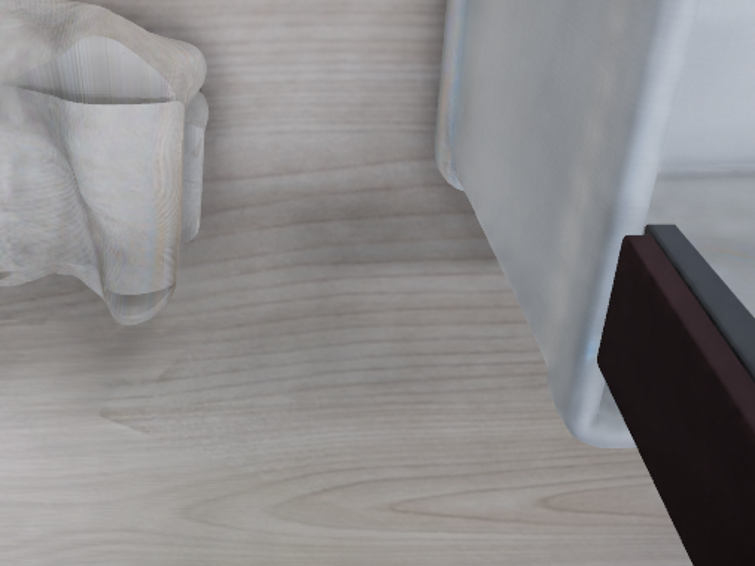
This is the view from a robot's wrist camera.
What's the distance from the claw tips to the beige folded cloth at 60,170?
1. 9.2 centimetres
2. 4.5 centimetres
1. 9.2 centimetres
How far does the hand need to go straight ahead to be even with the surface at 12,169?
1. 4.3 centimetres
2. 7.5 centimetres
2. 7.5 centimetres
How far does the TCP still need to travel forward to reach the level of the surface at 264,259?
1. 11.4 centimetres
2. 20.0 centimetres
1. 11.4 centimetres
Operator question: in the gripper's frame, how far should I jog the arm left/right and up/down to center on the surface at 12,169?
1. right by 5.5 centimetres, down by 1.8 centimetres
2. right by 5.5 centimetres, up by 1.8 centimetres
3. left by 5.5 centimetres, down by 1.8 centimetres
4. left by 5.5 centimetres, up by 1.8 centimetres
3. left by 5.5 centimetres, down by 1.8 centimetres
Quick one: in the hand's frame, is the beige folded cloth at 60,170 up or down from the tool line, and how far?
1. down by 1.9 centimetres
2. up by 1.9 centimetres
1. down by 1.9 centimetres
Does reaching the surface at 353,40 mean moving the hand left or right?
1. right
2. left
1. right
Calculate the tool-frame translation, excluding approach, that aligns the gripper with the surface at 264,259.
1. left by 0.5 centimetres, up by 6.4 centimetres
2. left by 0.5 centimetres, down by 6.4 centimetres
2. left by 0.5 centimetres, down by 6.4 centimetres
